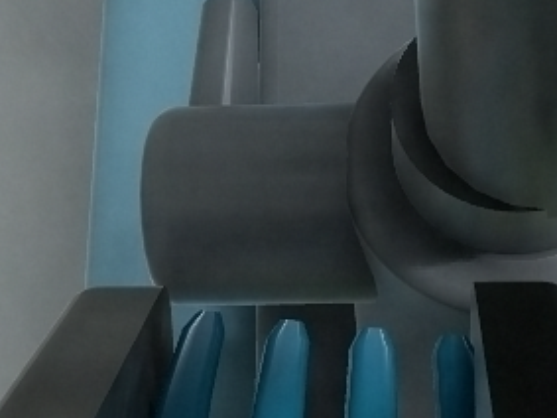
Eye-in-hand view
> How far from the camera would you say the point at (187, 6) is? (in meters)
About 0.180 m
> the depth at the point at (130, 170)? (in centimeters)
About 17.1 cm
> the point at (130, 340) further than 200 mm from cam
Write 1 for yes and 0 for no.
0
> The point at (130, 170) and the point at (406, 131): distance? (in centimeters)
About 7.6 cm
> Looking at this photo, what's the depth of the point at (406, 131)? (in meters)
About 0.099 m
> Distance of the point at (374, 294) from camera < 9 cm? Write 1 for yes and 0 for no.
0
